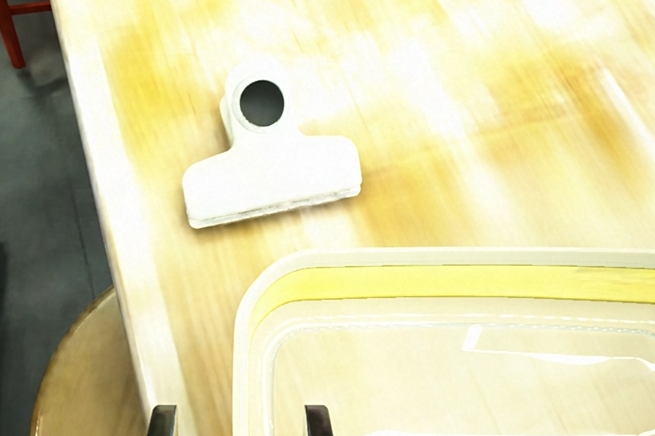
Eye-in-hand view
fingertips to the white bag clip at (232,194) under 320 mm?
yes
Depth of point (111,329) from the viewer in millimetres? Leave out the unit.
585
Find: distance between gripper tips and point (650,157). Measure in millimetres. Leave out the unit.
297
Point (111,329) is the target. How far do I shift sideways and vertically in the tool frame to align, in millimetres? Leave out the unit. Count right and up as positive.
-128, -140
